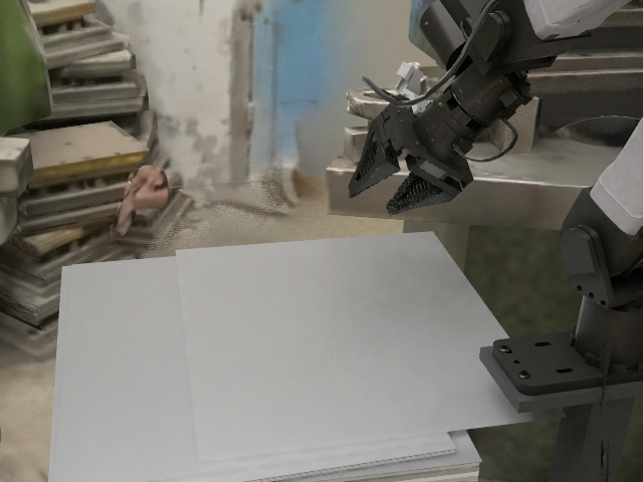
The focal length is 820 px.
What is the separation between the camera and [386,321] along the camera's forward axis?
0.861 meters

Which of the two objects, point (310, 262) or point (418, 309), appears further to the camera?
point (310, 262)

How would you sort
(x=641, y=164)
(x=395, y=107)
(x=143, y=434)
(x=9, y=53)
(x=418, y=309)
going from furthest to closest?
1. (x=9, y=53)
2. (x=418, y=309)
3. (x=395, y=107)
4. (x=143, y=434)
5. (x=641, y=164)

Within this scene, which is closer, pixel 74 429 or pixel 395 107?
pixel 74 429

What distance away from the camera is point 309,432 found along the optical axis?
2.311 feet

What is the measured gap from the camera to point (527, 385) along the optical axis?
26.80 inches

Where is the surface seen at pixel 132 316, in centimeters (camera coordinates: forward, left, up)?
(85.8, 19.7, -7.9)

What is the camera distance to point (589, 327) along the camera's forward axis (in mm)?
703

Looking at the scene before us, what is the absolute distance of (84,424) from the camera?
70.8 centimetres

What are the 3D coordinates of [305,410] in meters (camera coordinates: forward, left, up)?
(0.730, 0.014, -0.150)

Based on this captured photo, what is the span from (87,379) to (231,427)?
15.4 cm

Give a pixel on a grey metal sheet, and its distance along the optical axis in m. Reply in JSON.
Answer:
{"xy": [318, 357], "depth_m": 0.801}

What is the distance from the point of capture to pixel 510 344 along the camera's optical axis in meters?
0.732

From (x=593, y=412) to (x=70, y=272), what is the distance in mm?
578

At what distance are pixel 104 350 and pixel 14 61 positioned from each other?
64.97 inches

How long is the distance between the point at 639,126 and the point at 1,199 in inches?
62.86

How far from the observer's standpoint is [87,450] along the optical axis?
67.9 centimetres

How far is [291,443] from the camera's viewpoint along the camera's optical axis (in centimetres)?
69.2
